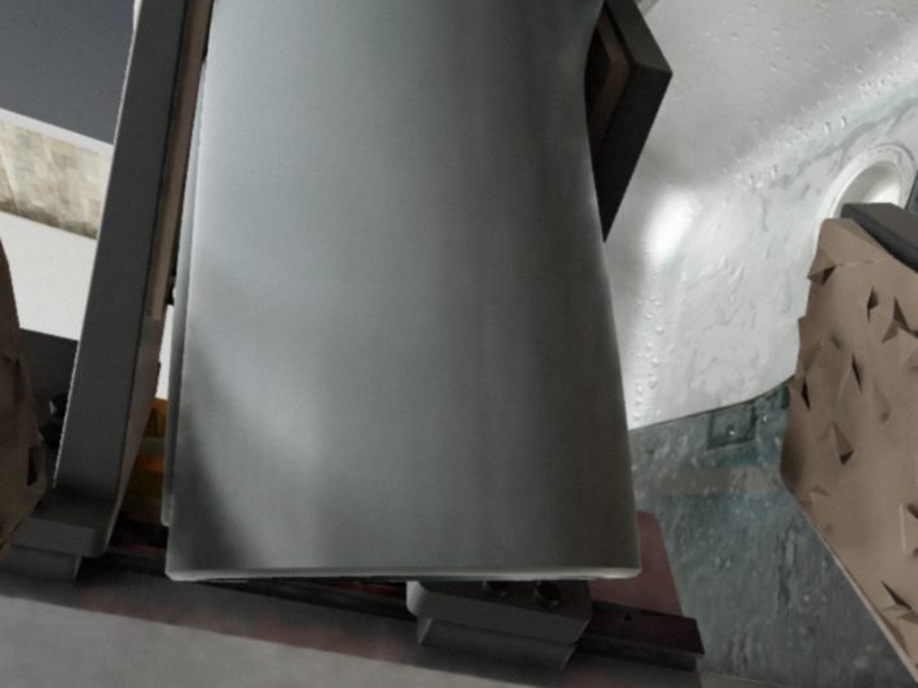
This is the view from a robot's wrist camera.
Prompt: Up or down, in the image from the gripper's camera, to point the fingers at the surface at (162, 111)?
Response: Up

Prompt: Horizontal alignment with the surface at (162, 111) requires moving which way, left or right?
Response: Left

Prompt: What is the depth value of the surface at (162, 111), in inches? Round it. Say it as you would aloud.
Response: Four inches

